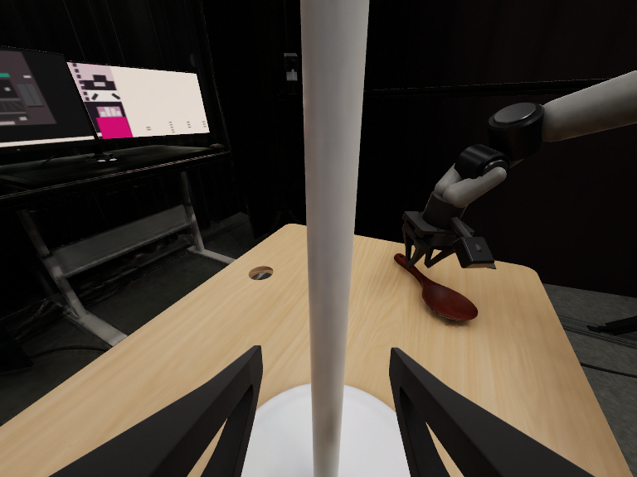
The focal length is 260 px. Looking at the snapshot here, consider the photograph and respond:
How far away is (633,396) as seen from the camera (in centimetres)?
90.1

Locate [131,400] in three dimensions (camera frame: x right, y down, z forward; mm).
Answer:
(-223, 193, 306)

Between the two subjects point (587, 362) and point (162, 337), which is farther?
point (587, 362)

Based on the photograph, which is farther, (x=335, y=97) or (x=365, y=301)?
(x=365, y=301)

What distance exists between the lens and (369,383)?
0.319 metres

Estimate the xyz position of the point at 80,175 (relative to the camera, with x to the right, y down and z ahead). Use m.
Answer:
(-0.807, -0.213, 0.872)

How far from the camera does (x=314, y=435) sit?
160 millimetres

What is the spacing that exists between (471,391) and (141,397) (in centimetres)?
39.6

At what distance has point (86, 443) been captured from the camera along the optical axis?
26.7 centimetres

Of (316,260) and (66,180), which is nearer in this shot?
(316,260)

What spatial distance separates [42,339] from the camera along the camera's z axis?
117.6cm

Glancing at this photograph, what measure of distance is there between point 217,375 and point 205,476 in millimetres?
30

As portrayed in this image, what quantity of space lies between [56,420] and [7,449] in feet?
0.123

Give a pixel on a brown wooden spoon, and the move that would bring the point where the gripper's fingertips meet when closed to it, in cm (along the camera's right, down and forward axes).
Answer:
(459, 307), offset (22.8, 6.3, 31.3)

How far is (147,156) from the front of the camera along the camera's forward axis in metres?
1.189

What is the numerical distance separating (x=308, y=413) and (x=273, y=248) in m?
0.398

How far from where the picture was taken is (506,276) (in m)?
0.509

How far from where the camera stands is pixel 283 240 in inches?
26.16
